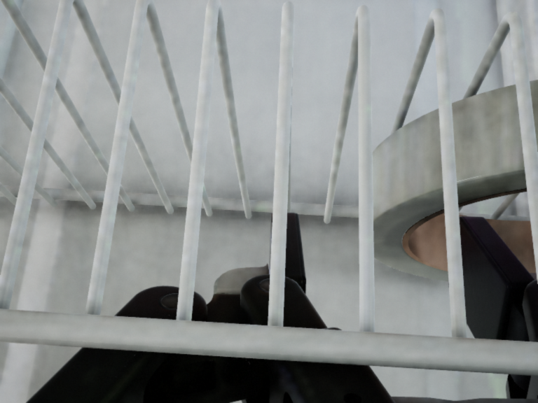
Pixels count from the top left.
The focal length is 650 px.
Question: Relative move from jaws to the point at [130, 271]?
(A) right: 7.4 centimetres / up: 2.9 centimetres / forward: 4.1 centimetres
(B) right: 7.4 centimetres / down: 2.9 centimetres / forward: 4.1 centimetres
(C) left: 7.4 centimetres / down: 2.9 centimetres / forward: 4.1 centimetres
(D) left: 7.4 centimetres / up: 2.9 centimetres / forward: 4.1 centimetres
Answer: C

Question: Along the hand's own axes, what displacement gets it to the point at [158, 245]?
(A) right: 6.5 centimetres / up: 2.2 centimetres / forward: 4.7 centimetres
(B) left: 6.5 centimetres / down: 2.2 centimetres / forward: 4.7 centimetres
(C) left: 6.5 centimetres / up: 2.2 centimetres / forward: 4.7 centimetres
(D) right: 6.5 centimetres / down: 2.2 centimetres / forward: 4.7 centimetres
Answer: B

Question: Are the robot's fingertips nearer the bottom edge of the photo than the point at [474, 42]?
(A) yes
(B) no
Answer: A

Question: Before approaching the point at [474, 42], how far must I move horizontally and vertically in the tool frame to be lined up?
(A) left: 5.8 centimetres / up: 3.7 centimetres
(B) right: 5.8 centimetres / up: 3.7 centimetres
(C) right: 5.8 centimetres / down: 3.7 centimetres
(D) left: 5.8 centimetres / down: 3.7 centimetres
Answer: B

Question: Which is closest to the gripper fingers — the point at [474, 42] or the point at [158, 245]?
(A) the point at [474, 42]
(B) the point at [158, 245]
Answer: B

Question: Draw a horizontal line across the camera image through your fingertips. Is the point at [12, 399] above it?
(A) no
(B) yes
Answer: A

